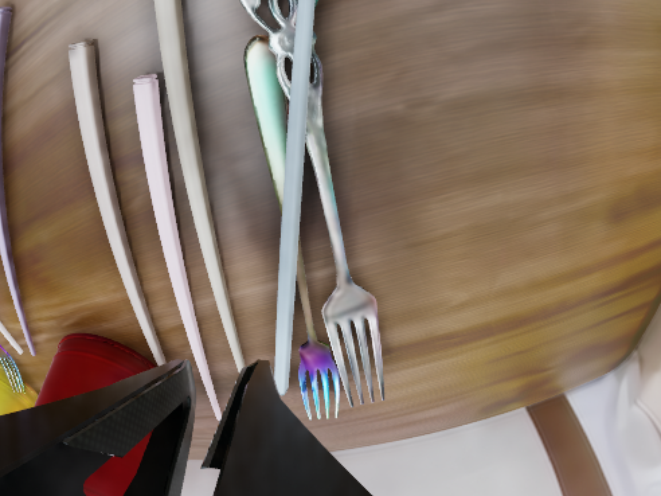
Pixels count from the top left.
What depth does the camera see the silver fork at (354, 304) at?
16.4 centimeters
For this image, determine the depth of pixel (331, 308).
16.3 centimeters
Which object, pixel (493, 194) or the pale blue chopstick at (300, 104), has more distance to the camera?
Pixel (493, 194)
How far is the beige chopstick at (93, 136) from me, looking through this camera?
10.1 centimeters
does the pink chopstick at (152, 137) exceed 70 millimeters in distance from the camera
Yep
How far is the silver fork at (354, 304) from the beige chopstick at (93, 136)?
13.3 centimeters
